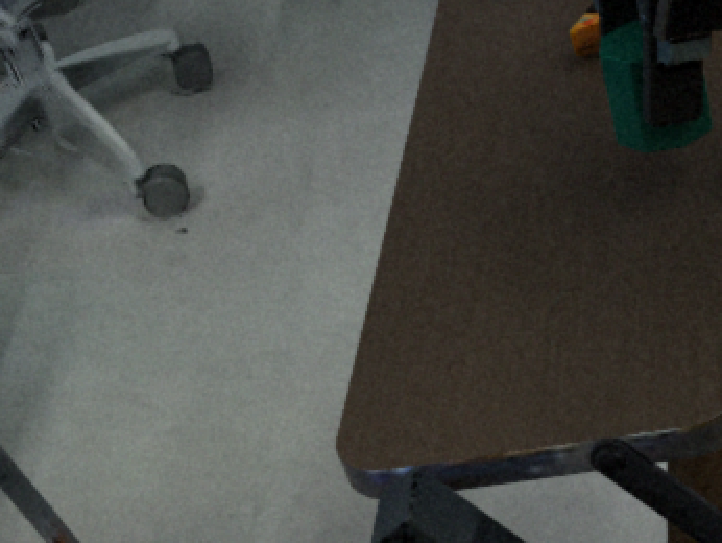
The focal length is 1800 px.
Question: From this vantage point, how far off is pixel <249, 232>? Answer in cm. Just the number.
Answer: 247

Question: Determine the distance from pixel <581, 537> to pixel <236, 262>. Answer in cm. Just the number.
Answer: 78

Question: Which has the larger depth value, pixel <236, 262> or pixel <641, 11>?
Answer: pixel <236, 262>

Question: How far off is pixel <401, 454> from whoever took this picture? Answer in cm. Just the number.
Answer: 64

